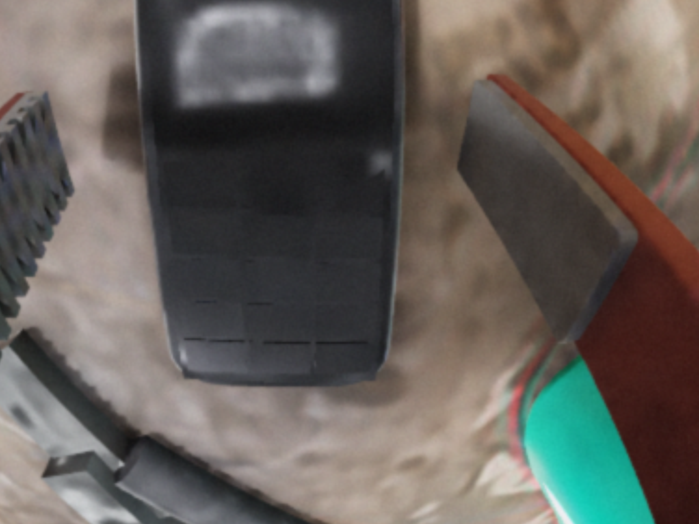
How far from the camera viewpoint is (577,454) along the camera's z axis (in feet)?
0.338

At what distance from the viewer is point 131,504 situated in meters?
0.108

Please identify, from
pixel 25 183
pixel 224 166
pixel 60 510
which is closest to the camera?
pixel 25 183

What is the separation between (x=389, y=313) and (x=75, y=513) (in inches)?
5.32

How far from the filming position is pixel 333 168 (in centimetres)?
7.9

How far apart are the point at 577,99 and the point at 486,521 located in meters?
0.151

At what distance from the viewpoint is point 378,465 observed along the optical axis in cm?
13.1

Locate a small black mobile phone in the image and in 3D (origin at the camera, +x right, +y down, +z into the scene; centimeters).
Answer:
(266, 181), at (-1.4, -1.4, 7.8)

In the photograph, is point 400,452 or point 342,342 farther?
point 400,452

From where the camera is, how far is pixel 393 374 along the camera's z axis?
0.117 meters

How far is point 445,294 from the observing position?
109 mm

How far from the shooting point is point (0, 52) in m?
0.069

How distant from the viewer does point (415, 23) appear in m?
0.083

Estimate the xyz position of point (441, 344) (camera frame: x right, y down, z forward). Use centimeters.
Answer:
(2.4, 2.1, 11.5)

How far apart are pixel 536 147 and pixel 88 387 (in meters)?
0.116

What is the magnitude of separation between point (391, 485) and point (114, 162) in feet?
0.405

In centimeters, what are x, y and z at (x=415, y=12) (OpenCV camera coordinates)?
(1.5, -4.9, 8.2)

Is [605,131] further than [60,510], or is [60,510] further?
[60,510]
